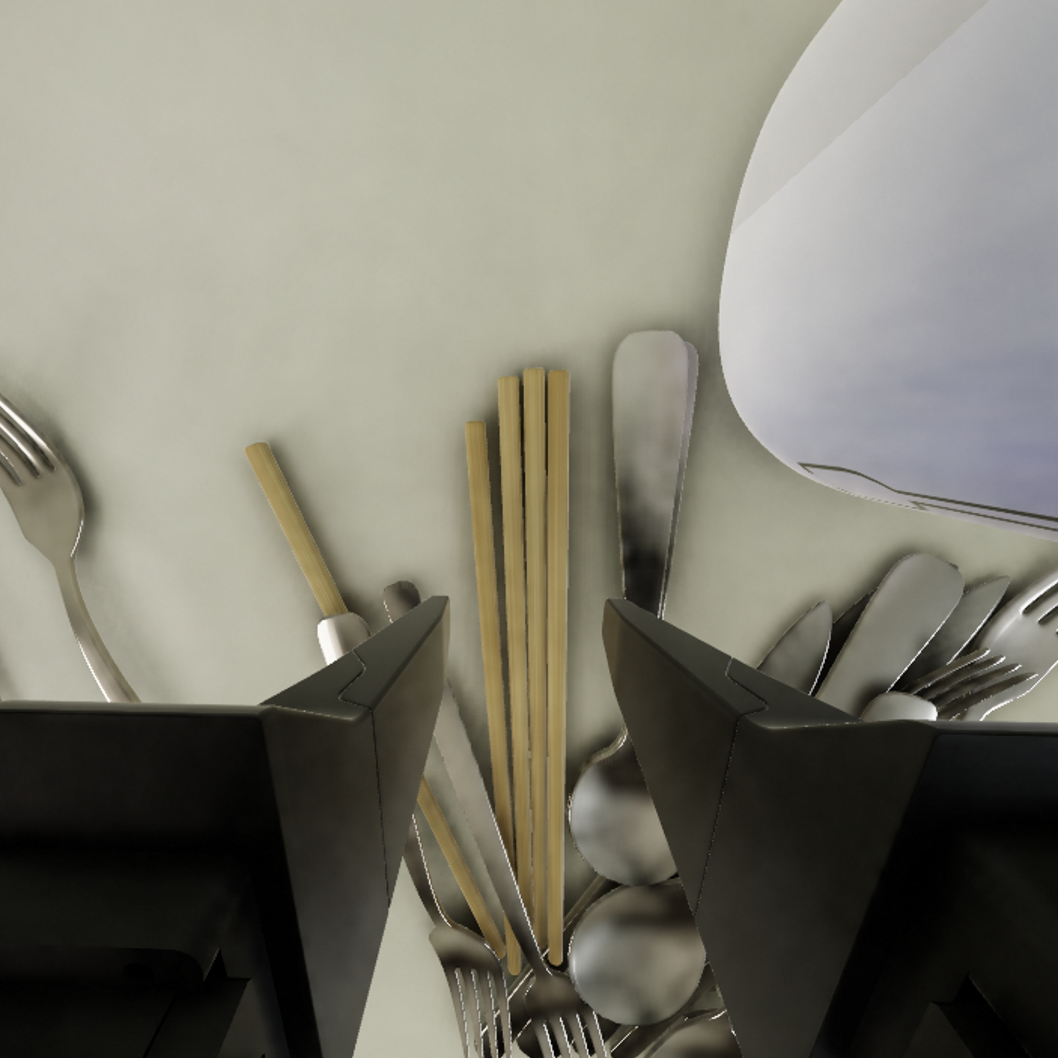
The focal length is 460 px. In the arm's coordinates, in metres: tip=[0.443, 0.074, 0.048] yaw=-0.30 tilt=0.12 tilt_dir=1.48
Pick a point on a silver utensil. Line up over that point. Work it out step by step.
Silver utensil: at (449, 944)
Going straight down, the gripper lands at: (522, 581)
Error right in the image ≈ -0.024 m
Error up in the image ≈ -0.141 m
Image right, in the arm's axes = (cos(yaw), sin(yaw)) = (cos(-0.30), sin(-0.30)) = (0.955, -0.296)
Image up, in the arm's axes = (-sin(yaw), cos(yaw)) = (0.296, 0.955)
Move = error right × image right + error up × image up = -0.024 × (0.955, -0.296) + (-0.141) × (0.296, 0.955) = (-0.065, -0.128) m
Target = tip + move = (0.443, 0.074) + (-0.065, -0.128) = (0.378, -0.054) m
Distance to move = √((-0.065)² + (-0.128)²) = 0.144 m
Lined up already (within 0.02 m)? 0.144 ≥ 0.02, so no
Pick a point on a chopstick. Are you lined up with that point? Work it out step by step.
Chopstick: at (307, 545)
Going straight down, the gripper lands at: (522, 581)
Error right in the image ≈ -0.066 m
Error up in the image ≈ 0.009 m
Image right, in the arm's axes = (cos(yaw), sin(yaw)) = (cos(-0.30), sin(-0.30)) = (0.955, -0.296)
Image up, in the arm's axes = (-sin(yaw), cos(yaw)) = (0.296, 0.955)
Move = error right × image right + error up × image up = -0.066 × (0.955, -0.296) + 0.009 × (0.296, 0.955) = (-0.060, 0.028) m
Target = tip + move = (0.443, 0.074) + (-0.060, 0.028) = (0.383, 0.102) m
Distance to move = √((-0.060)² + 0.028²) = 0.066 m
Lined up (within 0.02 m)? 0.066 ≥ 0.02, so no
